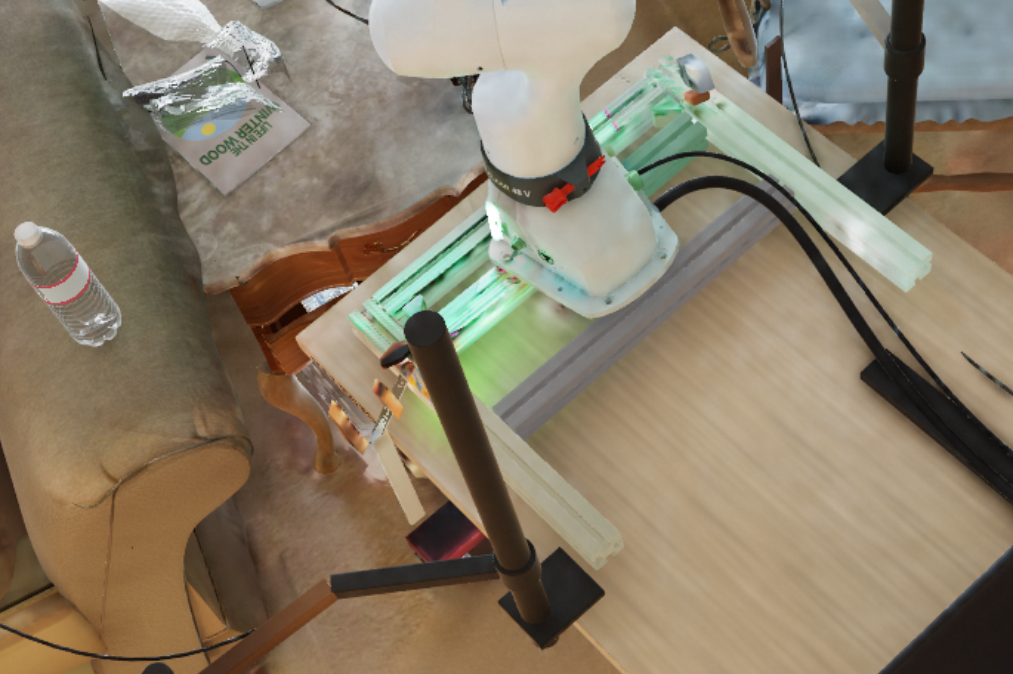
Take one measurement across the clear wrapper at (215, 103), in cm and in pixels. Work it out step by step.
Actual size ≈ 15.6 cm
Edges: (152, 116), (262, 95)
Size in the image = √((262 - 152)² + (116 - 95)²) = 112 px
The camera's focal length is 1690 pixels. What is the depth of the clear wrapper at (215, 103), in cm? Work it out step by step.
Distance = focal length · actual size / size in the image = 1690 · 15.6 / 112 = 235.4 cm
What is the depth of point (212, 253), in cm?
223.8
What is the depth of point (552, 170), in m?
1.76
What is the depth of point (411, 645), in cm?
251.6
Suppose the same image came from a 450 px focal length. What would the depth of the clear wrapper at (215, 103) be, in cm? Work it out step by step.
Distance = focal length · actual size / size in the image = 450 · 15.6 / 112 = 62.7 cm
